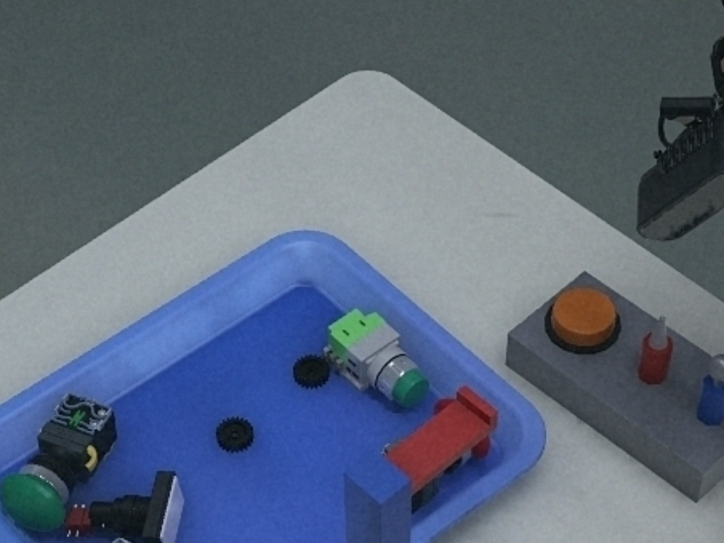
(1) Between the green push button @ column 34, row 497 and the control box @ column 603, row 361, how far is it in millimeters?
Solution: Approximately 333 millimeters.
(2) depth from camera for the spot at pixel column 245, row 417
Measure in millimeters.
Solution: Maybe 1021 millimeters.
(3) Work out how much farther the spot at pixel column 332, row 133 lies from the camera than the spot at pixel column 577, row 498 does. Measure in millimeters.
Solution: Close to 204 millimeters.
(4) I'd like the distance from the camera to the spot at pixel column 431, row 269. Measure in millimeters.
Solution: Somewhere near 1101 millimeters.
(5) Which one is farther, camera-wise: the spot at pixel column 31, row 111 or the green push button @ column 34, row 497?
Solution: That's the spot at pixel column 31, row 111.
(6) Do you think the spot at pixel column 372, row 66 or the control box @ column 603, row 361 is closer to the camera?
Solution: Closer: the control box @ column 603, row 361
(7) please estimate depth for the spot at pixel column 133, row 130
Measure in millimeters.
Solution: Maybe 2244 millimeters.
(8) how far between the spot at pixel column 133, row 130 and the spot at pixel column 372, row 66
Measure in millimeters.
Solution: 328 millimeters or so.
